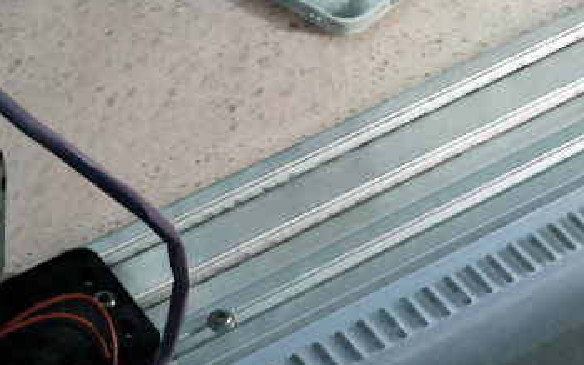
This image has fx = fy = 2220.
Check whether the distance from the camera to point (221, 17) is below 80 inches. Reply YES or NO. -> YES
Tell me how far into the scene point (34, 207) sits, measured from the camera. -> The camera is separated from point (34, 207) by 39.3 inches.
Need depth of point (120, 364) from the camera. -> In camera coordinates, point (120, 364) has a depth of 36.1 inches.
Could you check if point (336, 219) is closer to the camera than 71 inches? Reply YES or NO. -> YES
